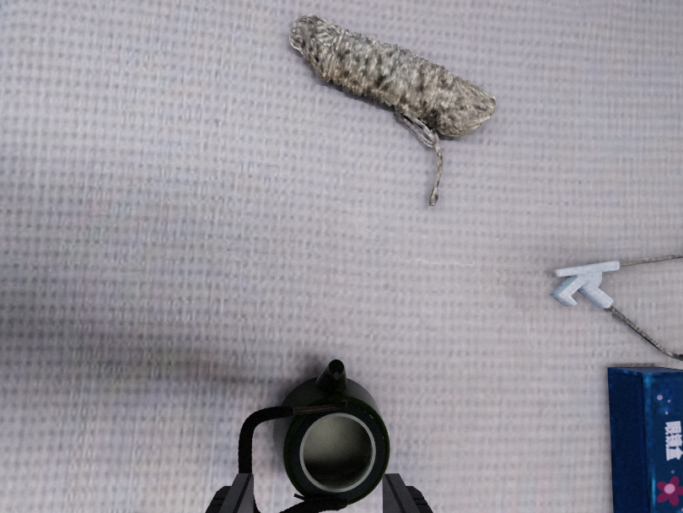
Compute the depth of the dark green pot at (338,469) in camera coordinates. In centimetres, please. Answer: 32.2
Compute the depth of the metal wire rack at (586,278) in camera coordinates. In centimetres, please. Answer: 38.4
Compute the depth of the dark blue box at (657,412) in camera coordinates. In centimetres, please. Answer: 35.1
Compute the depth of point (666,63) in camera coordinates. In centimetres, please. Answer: 44.8
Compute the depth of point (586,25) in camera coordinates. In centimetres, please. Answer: 43.5
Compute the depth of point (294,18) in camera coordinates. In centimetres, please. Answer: 37.2
